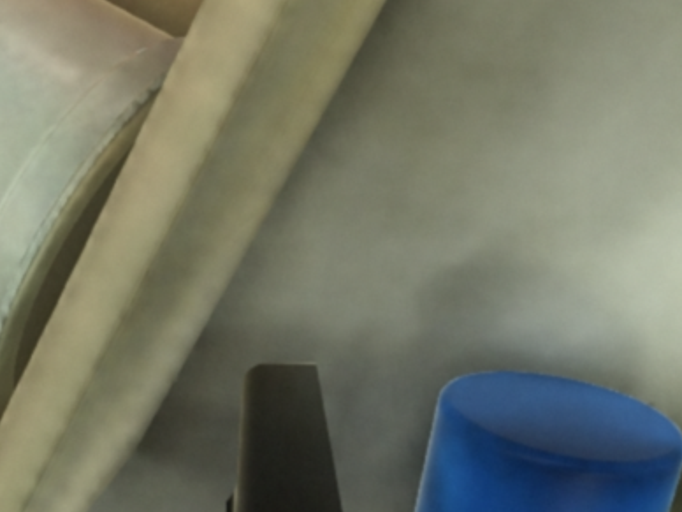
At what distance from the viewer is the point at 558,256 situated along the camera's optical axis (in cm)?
11.7

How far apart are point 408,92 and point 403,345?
3.4 centimetres

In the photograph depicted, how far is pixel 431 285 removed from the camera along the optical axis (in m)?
0.119

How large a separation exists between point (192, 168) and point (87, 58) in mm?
29

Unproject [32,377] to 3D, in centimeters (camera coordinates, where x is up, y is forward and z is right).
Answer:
(-0.9, 6.0, -2.2)

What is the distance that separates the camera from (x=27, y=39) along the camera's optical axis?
79mm

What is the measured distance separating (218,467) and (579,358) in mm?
55

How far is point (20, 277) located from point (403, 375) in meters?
0.066

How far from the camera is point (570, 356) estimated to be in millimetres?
120

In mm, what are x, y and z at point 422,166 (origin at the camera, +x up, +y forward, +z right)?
(12, 116, 11)

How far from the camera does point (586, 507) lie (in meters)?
0.094

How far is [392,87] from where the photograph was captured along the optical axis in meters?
0.114

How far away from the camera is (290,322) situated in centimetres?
12.3

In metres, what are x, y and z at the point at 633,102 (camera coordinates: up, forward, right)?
(0.019, 0.112, 0.036)

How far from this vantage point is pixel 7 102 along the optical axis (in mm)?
75

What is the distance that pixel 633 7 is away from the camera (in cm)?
11.0
